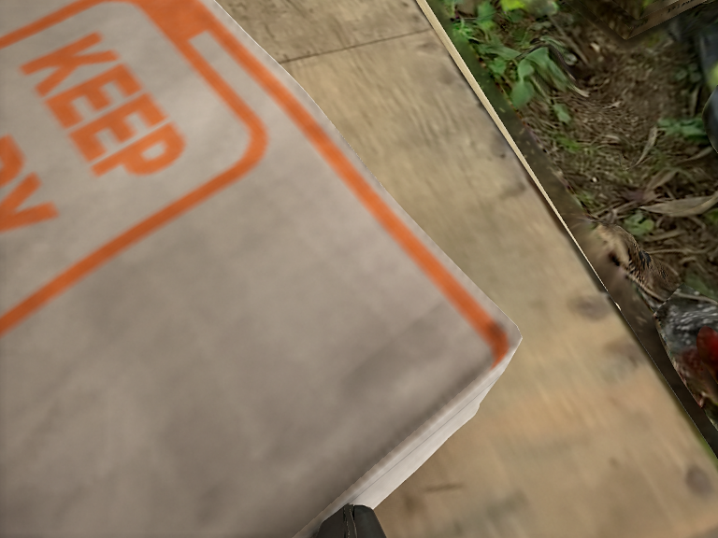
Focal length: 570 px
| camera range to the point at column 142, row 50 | 4.7 inches. |
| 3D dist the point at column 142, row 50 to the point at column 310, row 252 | 2.4 inches. |
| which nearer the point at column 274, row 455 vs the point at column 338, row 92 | The point at column 274, row 455. |
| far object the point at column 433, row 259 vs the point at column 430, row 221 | The point at column 430, row 221. |
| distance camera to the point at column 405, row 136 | 10.0 inches. |
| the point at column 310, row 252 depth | 3.7 inches. |
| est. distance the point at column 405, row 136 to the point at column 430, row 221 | 1.8 inches. |
